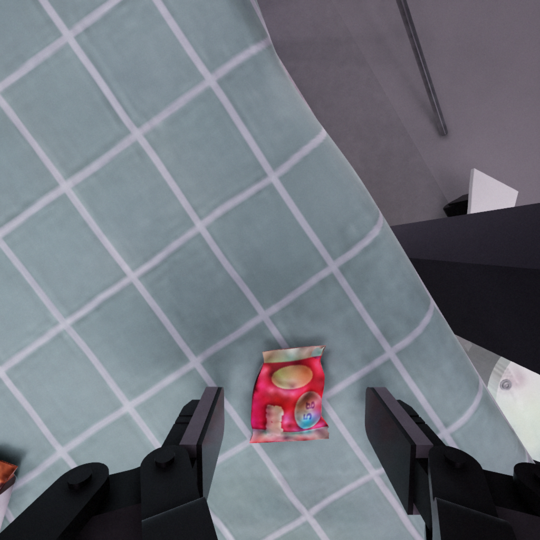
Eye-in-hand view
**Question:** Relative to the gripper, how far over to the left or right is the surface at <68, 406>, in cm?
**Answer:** 10.5 cm left.

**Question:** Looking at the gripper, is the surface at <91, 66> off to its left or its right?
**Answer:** That's left.

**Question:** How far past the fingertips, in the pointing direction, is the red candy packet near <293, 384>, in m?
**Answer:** Around 0.005 m forward.

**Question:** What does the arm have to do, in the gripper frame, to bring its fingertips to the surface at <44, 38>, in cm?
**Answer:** It's 10.5 cm left, 15.5 cm up and 1.4 cm forward in the gripper's frame.

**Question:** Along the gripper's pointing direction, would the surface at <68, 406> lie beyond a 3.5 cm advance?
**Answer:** No.

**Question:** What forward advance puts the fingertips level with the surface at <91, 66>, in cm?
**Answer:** Approx. 1.4 cm.

